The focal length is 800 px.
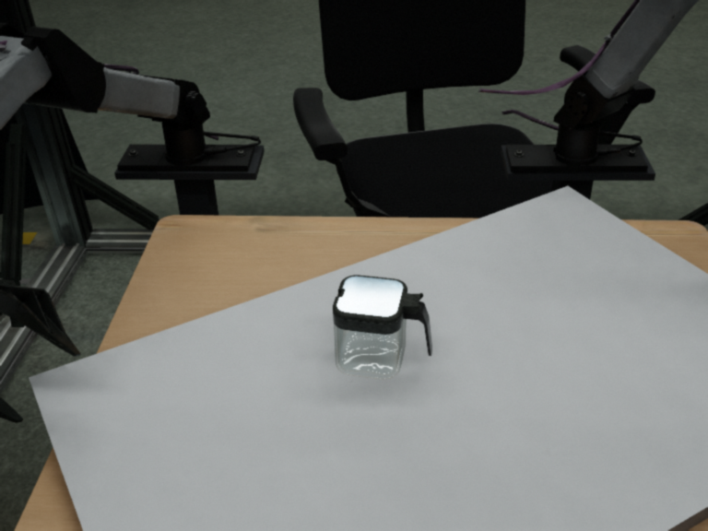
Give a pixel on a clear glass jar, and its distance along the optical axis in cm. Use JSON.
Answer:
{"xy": [380, 336], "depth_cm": 85.3}

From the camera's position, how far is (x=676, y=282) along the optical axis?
1025mm

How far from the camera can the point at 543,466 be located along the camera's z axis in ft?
2.583

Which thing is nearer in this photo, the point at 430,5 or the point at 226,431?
the point at 226,431

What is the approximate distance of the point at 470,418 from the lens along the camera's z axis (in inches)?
33.19

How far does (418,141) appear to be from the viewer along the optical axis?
1783mm

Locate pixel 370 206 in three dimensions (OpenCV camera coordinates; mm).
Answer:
(31, -111, 1519)

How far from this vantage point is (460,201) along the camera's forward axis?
1.572 metres

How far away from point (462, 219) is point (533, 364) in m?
0.343

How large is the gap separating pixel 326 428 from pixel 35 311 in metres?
0.318

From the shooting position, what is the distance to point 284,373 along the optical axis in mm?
904

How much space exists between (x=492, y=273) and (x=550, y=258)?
0.087 m

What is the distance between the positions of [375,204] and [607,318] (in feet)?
2.235

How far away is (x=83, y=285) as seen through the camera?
216.3 cm

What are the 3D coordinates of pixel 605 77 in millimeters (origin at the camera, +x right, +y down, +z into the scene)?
(355, -265, 1133)

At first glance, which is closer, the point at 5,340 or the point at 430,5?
the point at 430,5

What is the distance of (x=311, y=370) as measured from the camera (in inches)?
35.74

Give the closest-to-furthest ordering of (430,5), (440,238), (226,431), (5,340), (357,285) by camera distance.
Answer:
(226,431)
(357,285)
(440,238)
(430,5)
(5,340)
